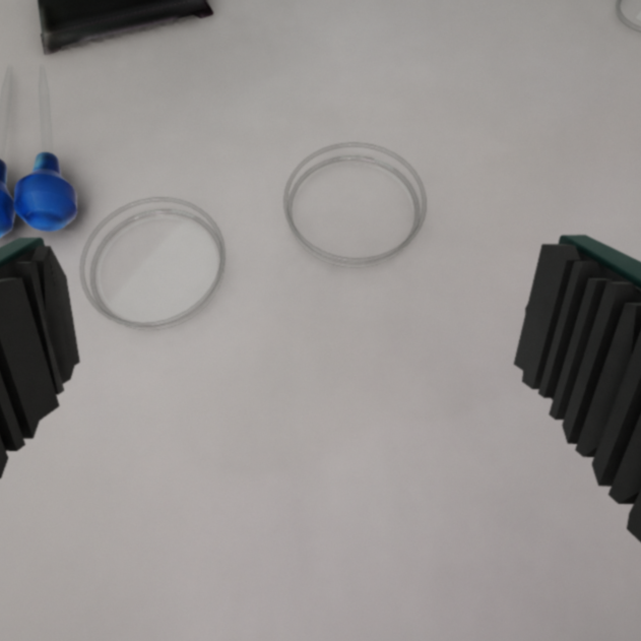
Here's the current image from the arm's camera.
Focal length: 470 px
the blue bulb pipette near (44, 202) distance from fingertips (inches): 9.9
axial distance tip to the petri dish near (362, 197) (inches): 9.1
side shift to align with the petri dish near (362, 197) (inches; count right as positive): 1.6
end effector tip to the spot at pixel (404, 287) distance (inches): 8.2
fingertip move to the spot at pixel (513, 636) (inches; positive means right and up and forward): (3.9, -7.4, 2.1)
